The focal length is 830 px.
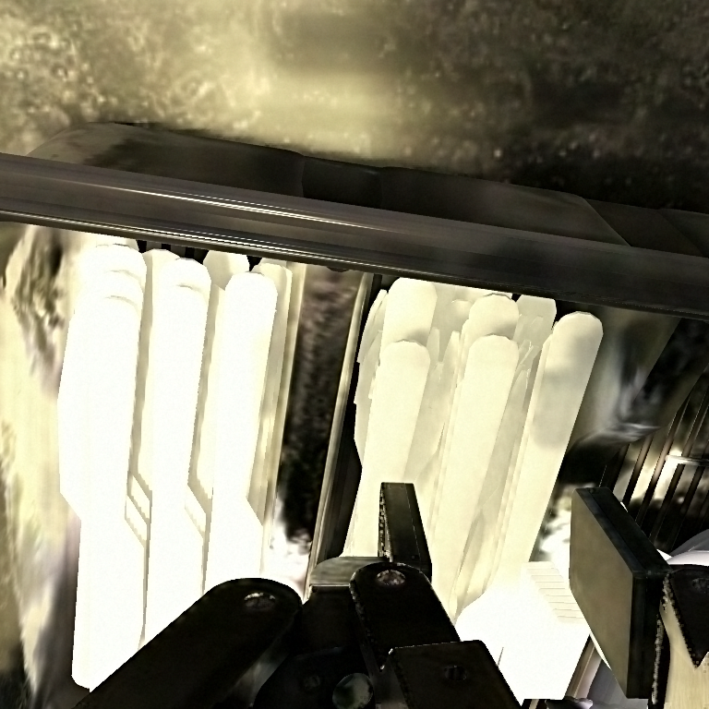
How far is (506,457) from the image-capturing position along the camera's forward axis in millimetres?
241

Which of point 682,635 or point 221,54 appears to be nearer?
point 682,635

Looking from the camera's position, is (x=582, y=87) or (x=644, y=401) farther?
(x=582, y=87)

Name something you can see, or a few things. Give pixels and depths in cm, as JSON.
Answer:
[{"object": "disposable knife", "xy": [113, 600], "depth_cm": 25.0}, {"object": "disposable fork", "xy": [458, 502], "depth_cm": 22.3}]

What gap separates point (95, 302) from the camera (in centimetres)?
20.7

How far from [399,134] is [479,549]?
0.415ft

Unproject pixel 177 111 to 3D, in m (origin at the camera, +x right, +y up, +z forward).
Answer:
(-0.049, 0.067, 0.229)

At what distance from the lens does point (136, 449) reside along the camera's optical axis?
0.239m

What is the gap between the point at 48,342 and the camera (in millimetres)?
233

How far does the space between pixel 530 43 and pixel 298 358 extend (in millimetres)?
105

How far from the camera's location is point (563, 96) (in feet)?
0.749

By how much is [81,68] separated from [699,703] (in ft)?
0.681

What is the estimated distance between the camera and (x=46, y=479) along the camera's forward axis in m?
0.251

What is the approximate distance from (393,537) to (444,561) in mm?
99

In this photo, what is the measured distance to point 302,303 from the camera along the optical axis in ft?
0.650

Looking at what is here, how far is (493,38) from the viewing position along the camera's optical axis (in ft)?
0.726

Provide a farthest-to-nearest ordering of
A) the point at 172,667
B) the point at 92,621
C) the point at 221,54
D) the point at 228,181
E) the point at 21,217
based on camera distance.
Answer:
the point at 92,621 > the point at 221,54 > the point at 228,181 > the point at 21,217 > the point at 172,667

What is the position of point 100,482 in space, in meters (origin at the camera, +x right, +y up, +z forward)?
(-0.071, -0.036, 0.231)
